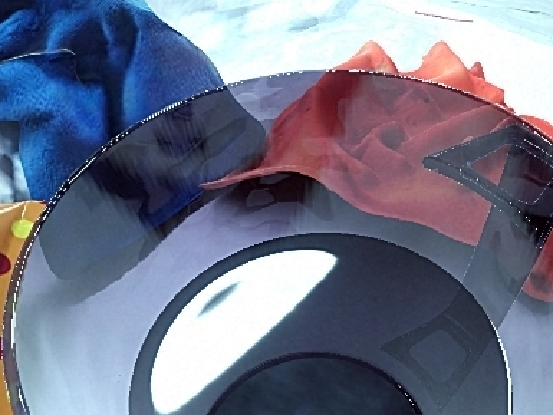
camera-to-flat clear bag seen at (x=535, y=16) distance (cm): 38.2
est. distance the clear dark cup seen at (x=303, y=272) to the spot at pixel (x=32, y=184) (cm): 13.7
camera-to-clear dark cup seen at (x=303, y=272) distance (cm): 9.4
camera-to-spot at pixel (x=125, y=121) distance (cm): 20.9
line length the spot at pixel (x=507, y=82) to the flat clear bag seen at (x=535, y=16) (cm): 18.9
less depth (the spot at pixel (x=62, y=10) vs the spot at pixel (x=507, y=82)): spot at pixel (x=62, y=10)
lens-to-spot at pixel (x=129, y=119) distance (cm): 21.0
